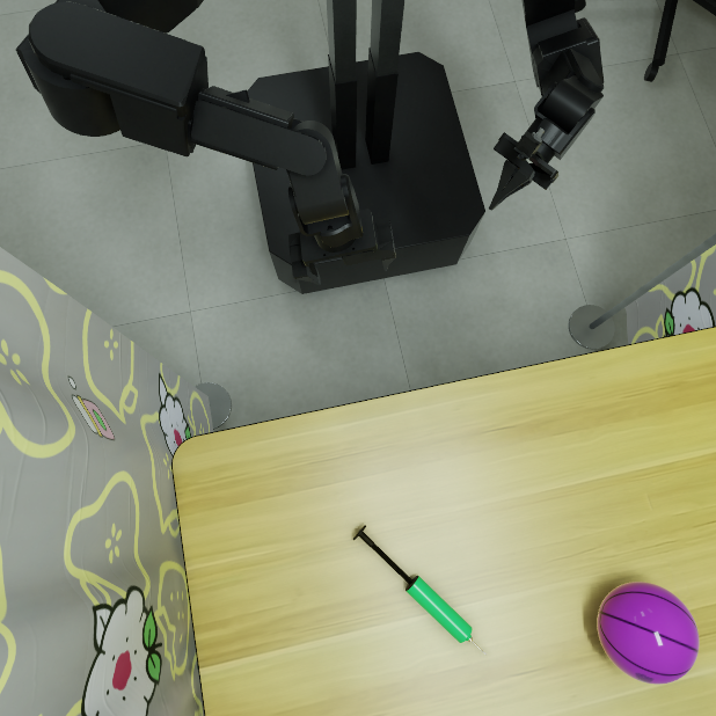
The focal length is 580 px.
How far is the spot at (309, 363) from where the picture was taken in centimeters?

174

Which is nearer to us in this shot, the green hand pump at (443, 608) or the spot at (676, 187)?

green hand pump at (443, 608)

Is the spot at (658, 289) nearer to the camera than the purple mini basketball at (633, 609), or the other way round?

purple mini basketball at (633, 609)

what is distance of the spot at (422, 97) to the camera
(in centimeters)

168

Depth estimate for the spot at (350, 473), please. (in centimeters)

94

So how far away from us is the spot at (283, 216) in this picture in centimeters?

159

